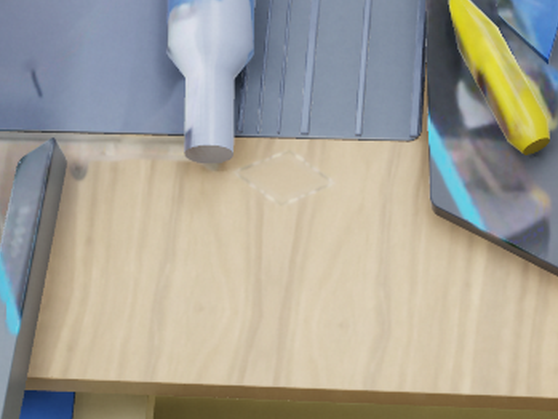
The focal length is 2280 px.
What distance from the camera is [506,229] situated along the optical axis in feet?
2.95

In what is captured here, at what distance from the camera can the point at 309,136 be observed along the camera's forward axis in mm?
935

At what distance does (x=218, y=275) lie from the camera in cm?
92.0

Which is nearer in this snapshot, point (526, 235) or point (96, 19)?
point (526, 235)

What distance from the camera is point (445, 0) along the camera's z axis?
938 millimetres

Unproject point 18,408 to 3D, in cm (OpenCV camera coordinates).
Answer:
(-10.4, 7.9, 90.6)

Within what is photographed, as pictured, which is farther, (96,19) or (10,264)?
(96,19)

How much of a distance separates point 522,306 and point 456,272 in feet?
0.10

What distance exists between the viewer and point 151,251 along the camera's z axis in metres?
0.93

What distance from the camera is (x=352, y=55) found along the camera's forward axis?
946mm

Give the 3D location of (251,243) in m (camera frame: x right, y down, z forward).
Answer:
(-0.011, 0.014, 0.923)

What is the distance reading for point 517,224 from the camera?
0.90 meters

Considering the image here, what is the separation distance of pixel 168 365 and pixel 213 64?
0.12 metres

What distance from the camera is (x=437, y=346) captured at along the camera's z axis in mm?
898

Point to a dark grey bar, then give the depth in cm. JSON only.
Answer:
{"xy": [11, 349], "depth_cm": 89.4}

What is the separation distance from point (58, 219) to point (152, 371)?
0.257ft

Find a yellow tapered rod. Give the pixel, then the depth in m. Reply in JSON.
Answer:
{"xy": [493, 59], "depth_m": 0.907}

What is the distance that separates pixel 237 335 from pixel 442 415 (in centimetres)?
19.8
